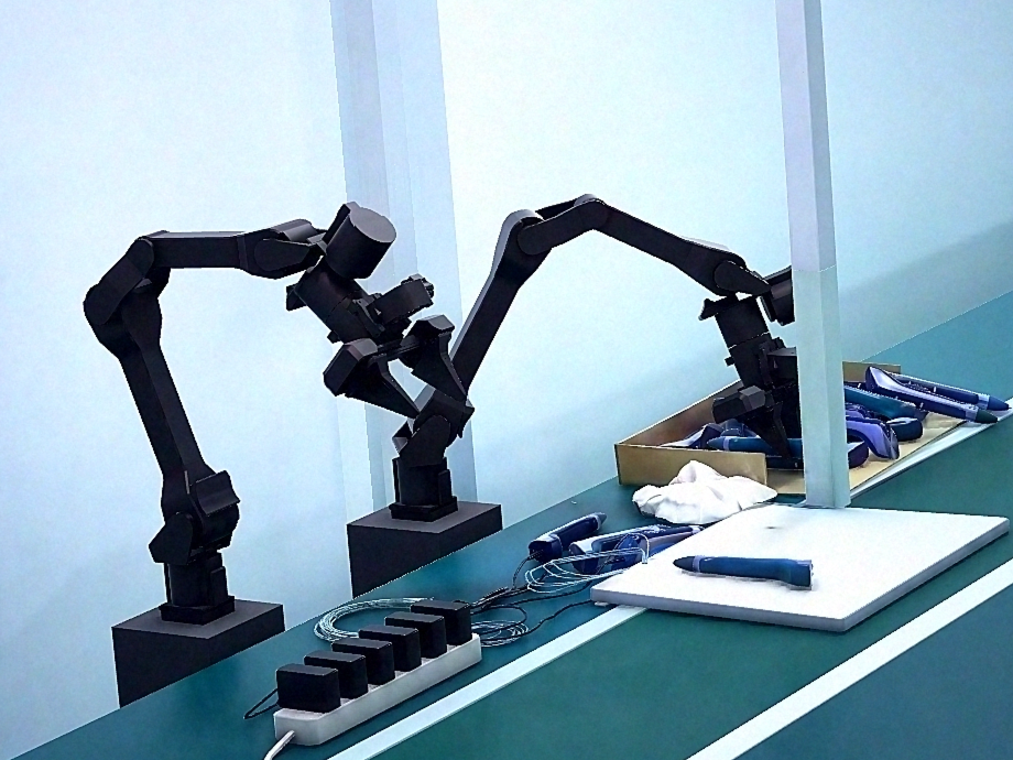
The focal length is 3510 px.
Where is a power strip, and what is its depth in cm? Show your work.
Position in the image: (402, 660)
Endpoints: (356, 637), (390, 707)
Size in pixels = sqrt((390 - 356)^2 + (707 - 637)^2) = 78 px
True size ≈ 8.0 cm
Depth = focal length * true size / size in pixels = 3510 * 8.0 / 78 = 360.0 cm
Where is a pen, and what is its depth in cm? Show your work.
Position in the image: (925, 399)
Endpoints: (865, 377), (996, 422)
Size in pixels = sqrt((996 - 865)^2 + (422 - 377)^2) = 139 px
True size ≈ 18.3 cm
Depth = focal length * true size / size in pixels = 3510 * 18.3 / 139 = 462.1 cm
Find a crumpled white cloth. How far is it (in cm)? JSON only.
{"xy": [703, 498], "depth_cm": 425.7}
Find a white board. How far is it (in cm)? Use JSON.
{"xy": [863, 558], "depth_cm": 399.2}
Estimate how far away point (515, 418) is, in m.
6.33
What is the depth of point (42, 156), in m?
5.51
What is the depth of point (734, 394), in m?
4.34
